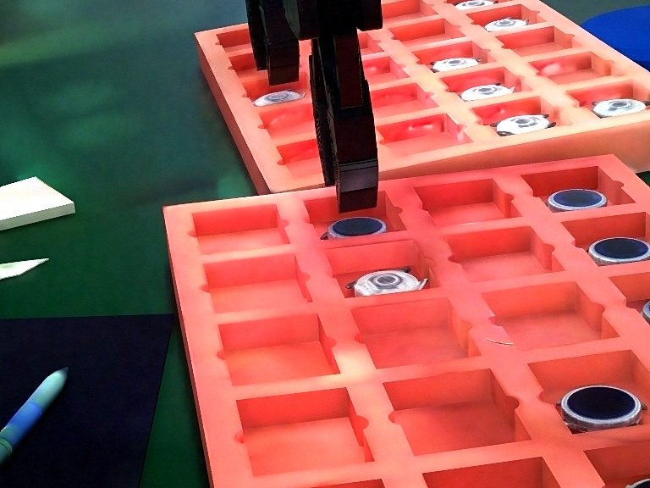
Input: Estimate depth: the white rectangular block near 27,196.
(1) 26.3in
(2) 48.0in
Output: (2) 48.0in
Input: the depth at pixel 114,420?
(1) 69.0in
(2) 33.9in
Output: (2) 33.9in
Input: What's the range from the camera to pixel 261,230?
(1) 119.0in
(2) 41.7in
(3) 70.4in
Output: (2) 41.7in
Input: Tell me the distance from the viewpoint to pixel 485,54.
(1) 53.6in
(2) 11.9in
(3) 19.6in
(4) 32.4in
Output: (1) 53.6in
